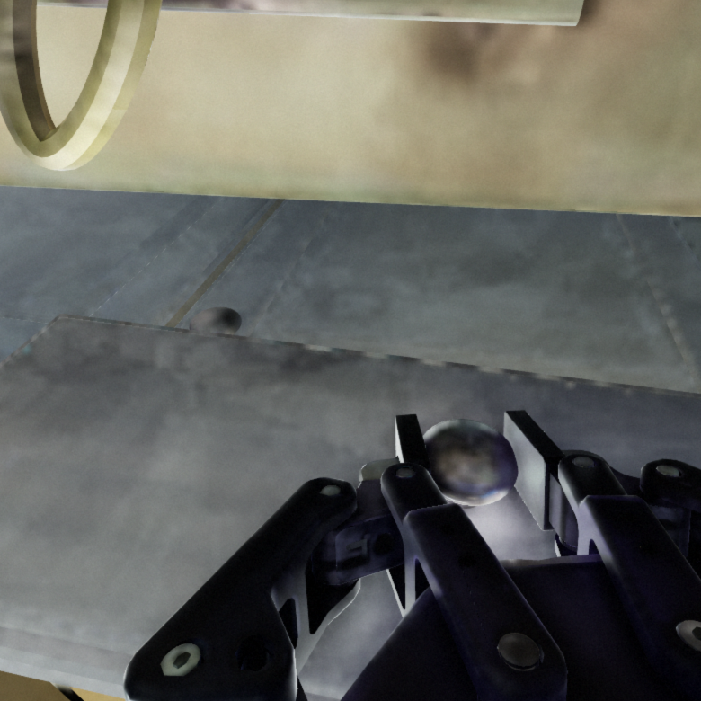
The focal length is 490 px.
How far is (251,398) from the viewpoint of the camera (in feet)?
0.665

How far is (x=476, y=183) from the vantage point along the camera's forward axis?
108 mm

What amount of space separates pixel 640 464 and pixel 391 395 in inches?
3.71

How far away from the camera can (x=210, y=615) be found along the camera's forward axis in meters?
0.083

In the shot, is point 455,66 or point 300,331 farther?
point 300,331

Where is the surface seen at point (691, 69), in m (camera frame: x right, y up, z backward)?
(0.064, 0.053, -0.085)

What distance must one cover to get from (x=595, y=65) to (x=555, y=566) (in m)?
0.095

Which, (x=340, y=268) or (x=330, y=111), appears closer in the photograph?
(x=330, y=111)

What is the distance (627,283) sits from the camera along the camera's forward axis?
38.6cm

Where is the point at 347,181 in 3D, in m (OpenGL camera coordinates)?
(0.000, 0.040, -0.116)

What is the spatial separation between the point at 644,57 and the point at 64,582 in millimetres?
192

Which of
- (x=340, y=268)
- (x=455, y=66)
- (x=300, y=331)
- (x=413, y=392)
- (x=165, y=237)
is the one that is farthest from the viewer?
(x=165, y=237)

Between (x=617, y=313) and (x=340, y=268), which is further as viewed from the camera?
(x=340, y=268)

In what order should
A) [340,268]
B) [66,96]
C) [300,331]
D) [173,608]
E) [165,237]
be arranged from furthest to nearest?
[165,237]
[340,268]
[300,331]
[173,608]
[66,96]

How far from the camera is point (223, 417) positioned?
19.5 centimetres

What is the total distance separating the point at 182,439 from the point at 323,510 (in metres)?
0.097

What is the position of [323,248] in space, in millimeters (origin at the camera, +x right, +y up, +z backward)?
(-22, 93, -444)

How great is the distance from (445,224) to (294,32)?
0.394 metres

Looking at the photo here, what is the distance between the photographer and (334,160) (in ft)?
0.372

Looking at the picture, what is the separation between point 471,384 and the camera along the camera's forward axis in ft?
0.669

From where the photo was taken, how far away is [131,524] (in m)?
0.162

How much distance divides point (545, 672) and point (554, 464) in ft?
0.241

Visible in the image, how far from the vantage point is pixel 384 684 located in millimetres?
71
